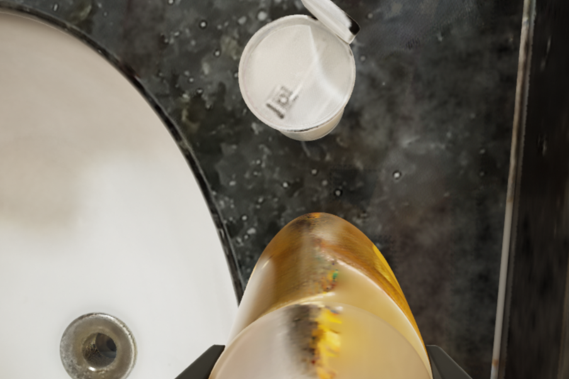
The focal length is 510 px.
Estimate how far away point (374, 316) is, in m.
0.09
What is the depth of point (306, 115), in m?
0.16
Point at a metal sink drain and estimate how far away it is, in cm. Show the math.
Position in the image: (88, 341)
Edge pixels: (64, 368), (132, 333)
Apparent span = √((132 − 64)² + (368 − 333)²) = 76 px
Real span ≈ 5.9 cm
Distance from the camera = focal length × real span / apparent span = 510 × 5.9 / 76 = 39.6 cm
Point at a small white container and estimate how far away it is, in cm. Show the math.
Position in the image: (279, 69)
Edge pixels: (257, 30), (348, 99)
Apparent span = √((348 − 257)² + (99 − 30)²) = 114 px
Real span ≈ 3.5 cm
Distance from the camera = focal length × real span / apparent span = 510 × 3.5 / 114 = 15.7 cm
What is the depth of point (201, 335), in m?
0.36
